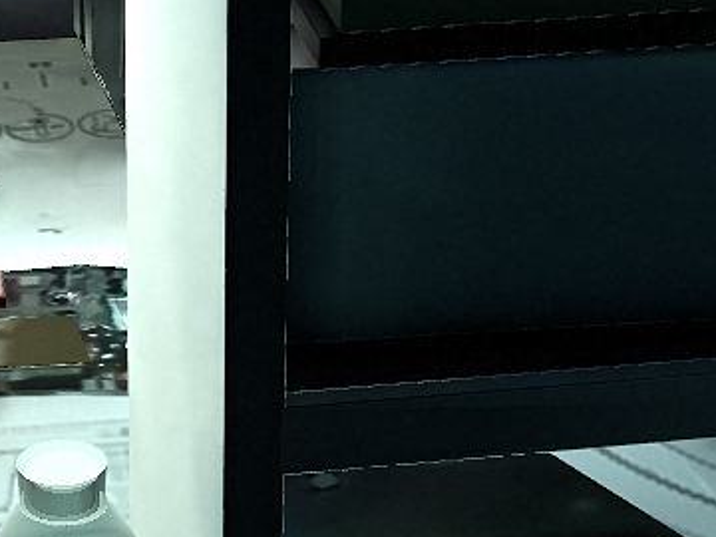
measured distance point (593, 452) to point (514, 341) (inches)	6.5
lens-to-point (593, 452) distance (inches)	23.9
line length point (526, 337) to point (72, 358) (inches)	7.9
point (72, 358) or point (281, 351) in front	point (281, 351)
